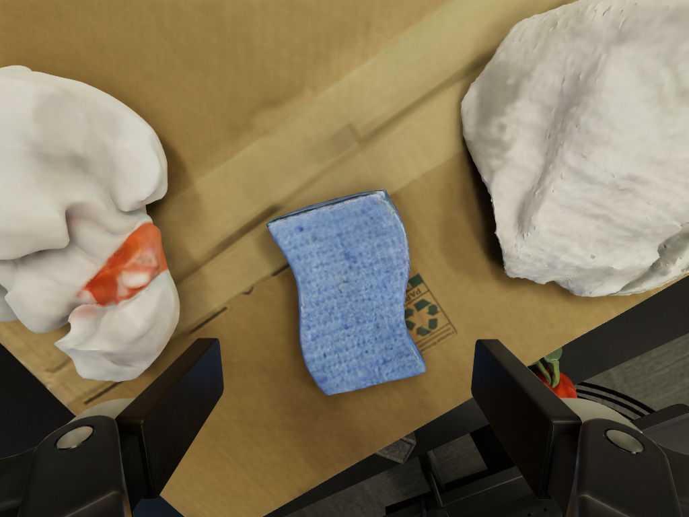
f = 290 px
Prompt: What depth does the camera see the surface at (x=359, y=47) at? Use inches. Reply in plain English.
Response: Estimated at 5.9 inches.

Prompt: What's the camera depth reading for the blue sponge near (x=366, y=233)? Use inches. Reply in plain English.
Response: The camera is 6.0 inches from the blue sponge near (x=366, y=233).

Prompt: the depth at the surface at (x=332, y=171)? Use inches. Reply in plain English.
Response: Estimated at 6.4 inches.

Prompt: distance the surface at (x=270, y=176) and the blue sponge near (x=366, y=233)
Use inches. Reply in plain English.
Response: The distance is about 2.5 inches.

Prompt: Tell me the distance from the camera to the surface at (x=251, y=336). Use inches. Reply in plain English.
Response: Depth: 7.4 inches.

